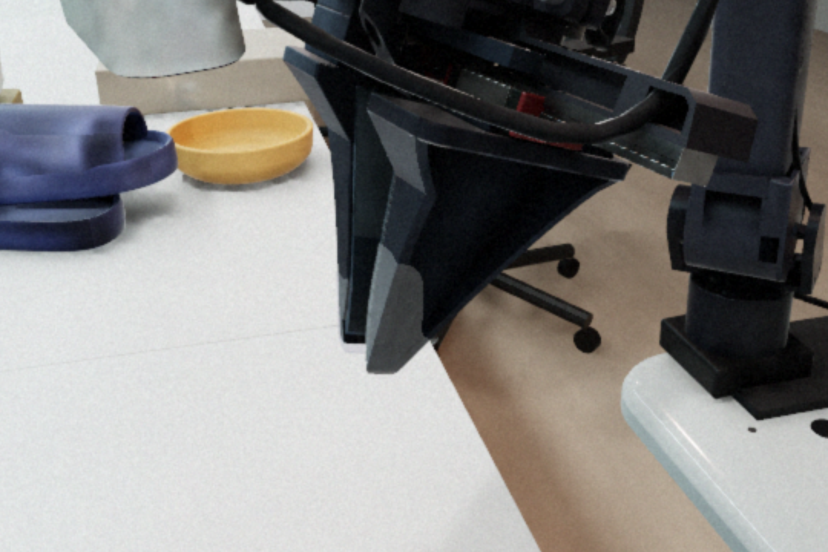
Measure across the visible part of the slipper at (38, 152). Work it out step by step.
Actual size ≈ 9.0 cm
Edge pixels: (34, 104), (43, 202)
Size in the image = √((43 − 34)² + (202 − 104)²) = 98 px
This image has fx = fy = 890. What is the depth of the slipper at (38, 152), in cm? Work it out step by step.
Distance from the camera = focal length × actual size / size in the image = 890 × 9.0 / 98 = 81.7 cm
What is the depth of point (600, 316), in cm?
212.6
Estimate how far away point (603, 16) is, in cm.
19.0
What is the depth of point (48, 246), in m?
0.76
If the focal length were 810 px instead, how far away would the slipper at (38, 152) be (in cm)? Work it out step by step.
Distance from the camera = focal length × actual size / size in the image = 810 × 9.0 / 98 = 74.4 cm
